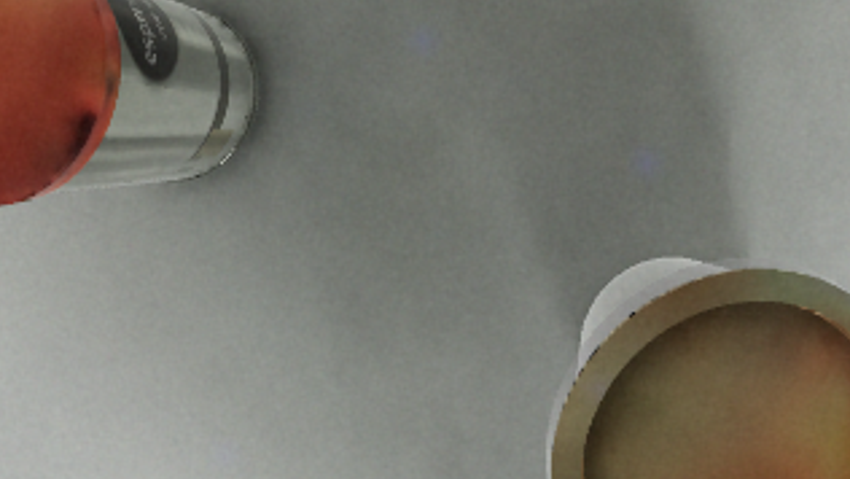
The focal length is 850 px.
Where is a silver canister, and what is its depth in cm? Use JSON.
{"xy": [211, 90], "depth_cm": 28.9}
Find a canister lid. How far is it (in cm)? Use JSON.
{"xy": [14, 130], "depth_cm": 21.5}
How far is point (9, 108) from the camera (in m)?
0.215
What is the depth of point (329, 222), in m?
0.342
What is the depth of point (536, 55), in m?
0.320
